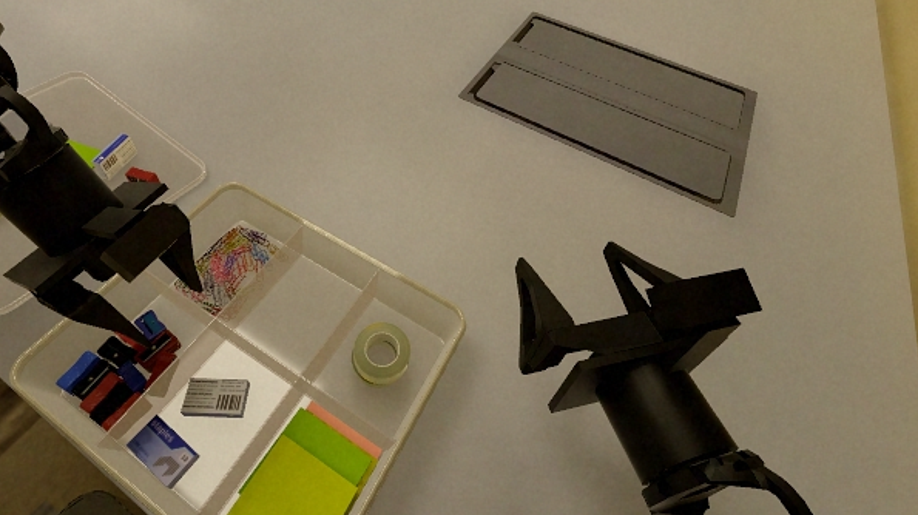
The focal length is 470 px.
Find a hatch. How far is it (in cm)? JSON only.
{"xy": [562, 108], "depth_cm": 72.1}
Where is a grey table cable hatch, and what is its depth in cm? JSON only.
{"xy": [565, 73], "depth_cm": 78.1}
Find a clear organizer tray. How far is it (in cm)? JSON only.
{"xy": [266, 327], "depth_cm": 46.7}
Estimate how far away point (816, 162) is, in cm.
68.8
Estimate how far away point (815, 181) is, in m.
0.663
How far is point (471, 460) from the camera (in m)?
0.408
